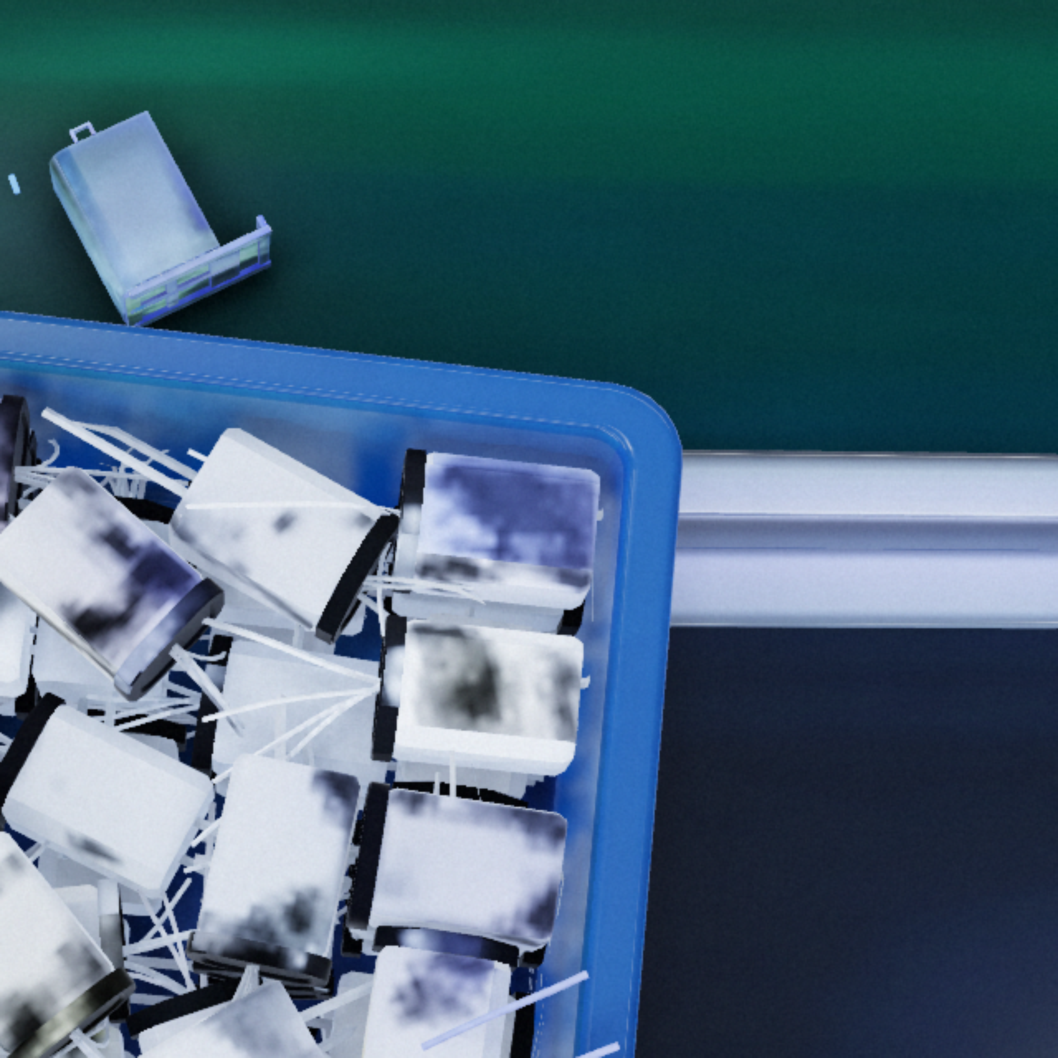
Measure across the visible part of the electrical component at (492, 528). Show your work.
Physical span ≈ 4.1 cm
Edges: (400, 518), (594, 541)
Apparent span = √((594 - 400)² + (541 - 518)²) = 195 px
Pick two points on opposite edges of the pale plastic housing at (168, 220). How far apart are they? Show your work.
Physical span ≈ 4.6 cm
Edges: (117, 124), (207, 295)
Apparent span = √((207 - 117)² + (295 - 124)²) = 193 px
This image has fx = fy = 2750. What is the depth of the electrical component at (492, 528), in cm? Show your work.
Depth = focal length · physical span / apparent span = 2750 · 4.1 / 195 = 57.8 cm
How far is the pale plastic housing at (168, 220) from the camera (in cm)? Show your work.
Depth = focal length · physical span / apparent span = 2750 · 4.6 / 193 = 65.5 cm
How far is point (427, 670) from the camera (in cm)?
56.8
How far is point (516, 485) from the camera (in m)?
0.58
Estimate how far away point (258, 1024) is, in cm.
54.7
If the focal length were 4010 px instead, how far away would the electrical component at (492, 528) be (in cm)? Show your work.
Depth = focal length · physical span / apparent span = 4010 · 4.1 / 195 = 84.3 cm
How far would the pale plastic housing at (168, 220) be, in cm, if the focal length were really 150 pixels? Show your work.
Depth = focal length · physical span / apparent span = 150 · 4.6 / 193 = 3.6 cm
